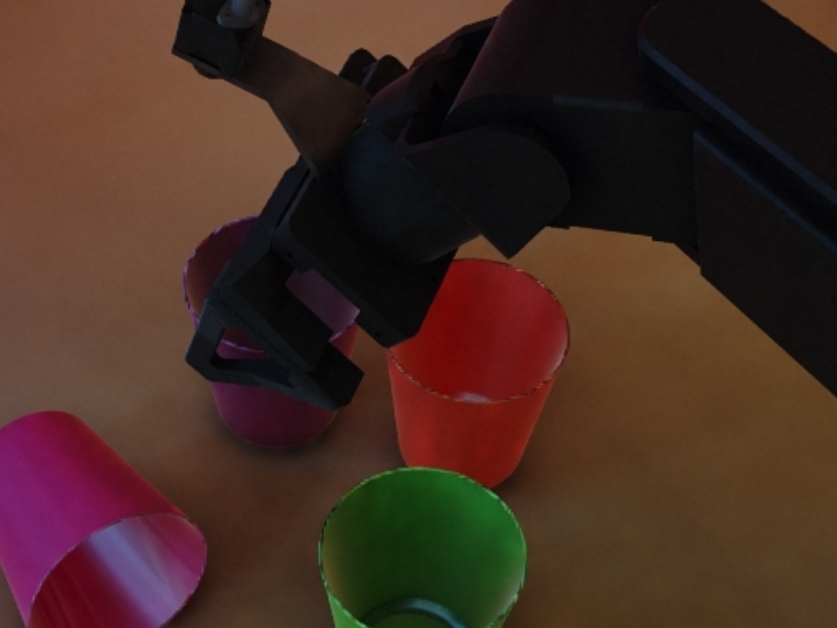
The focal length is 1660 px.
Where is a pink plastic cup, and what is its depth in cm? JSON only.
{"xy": [50, 537], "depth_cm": 63.3}
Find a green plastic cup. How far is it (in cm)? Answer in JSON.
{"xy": [433, 577], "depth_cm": 68.9}
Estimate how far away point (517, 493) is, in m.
0.74
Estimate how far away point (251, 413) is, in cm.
72.2
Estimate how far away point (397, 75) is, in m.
0.64
